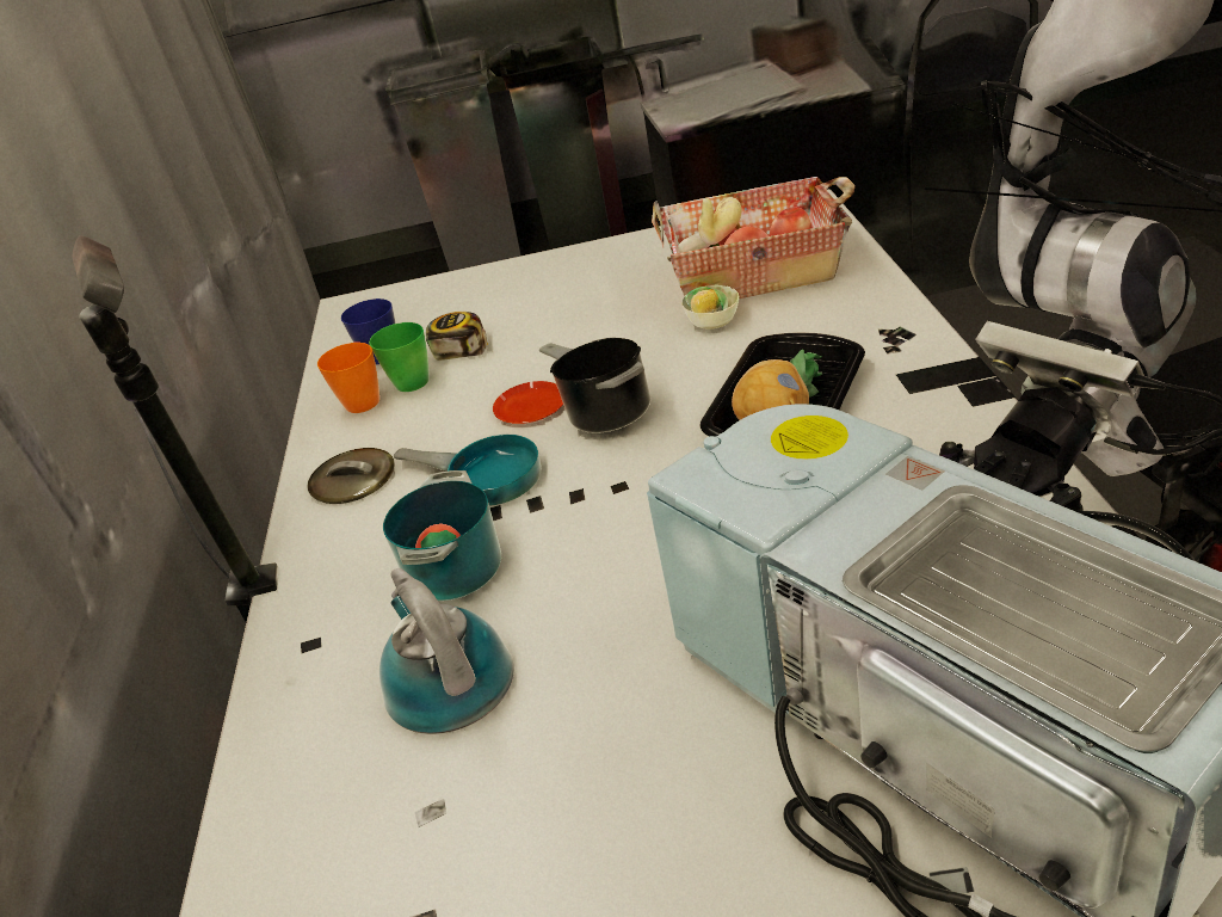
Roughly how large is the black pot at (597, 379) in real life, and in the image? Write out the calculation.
True span ≈ 10.9 cm
Edge pixels: (559, 391), (645, 373)
Span in pixels = sqrt((645 - 559)^2 + (391 - 373)^2) = 88 px
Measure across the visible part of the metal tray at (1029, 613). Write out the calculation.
True span ≈ 22.5 cm
Edge pixels: (906, 520), (1214, 691)
Span in pixels = sqrt((1214 - 906)^2 + (691 - 520)^2) = 352 px
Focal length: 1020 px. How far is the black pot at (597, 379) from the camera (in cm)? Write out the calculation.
Depth = focal length * true span / span in pixels = 1020 * 10.9 / 88 = 126.3 cm
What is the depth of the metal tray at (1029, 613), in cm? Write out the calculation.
Depth = focal length * true span / span in pixels = 1020 * 22.5 / 352 = 65.2 cm
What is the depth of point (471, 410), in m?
1.391
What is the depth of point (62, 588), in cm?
129.3
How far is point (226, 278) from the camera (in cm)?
225.2
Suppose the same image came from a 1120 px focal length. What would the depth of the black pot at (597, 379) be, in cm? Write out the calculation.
Depth = focal length * true span / span in pixels = 1120 * 10.9 / 88 = 138.7 cm
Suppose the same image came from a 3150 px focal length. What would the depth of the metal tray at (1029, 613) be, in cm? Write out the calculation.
Depth = focal length * true span / span in pixels = 3150 * 22.5 / 352 = 201.3 cm
